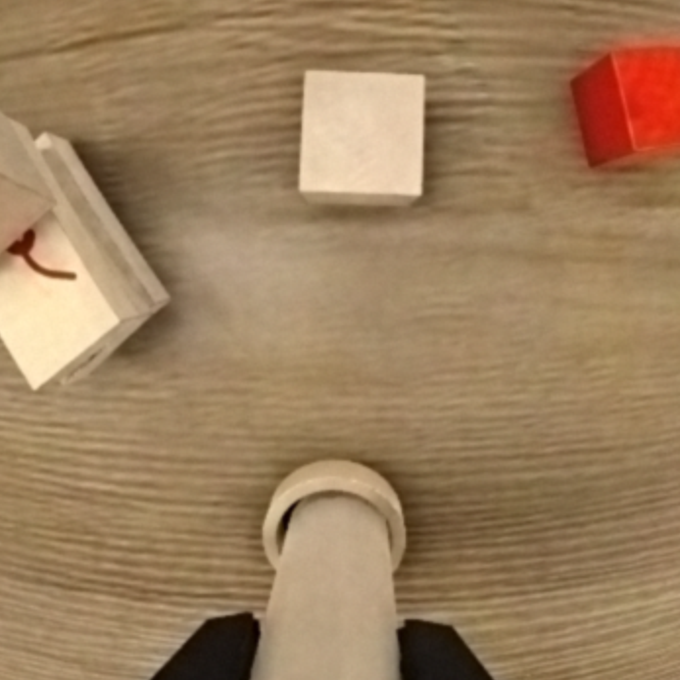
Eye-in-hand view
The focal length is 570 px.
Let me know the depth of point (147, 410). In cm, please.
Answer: 16.9 cm.
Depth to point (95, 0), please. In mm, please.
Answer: 149 mm.
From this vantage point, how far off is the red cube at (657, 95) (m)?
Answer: 0.123 m.
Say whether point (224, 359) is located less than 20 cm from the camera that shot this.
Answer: Yep.
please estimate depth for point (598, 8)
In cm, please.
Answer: 14.7 cm.
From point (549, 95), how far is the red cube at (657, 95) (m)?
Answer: 0.037 m.
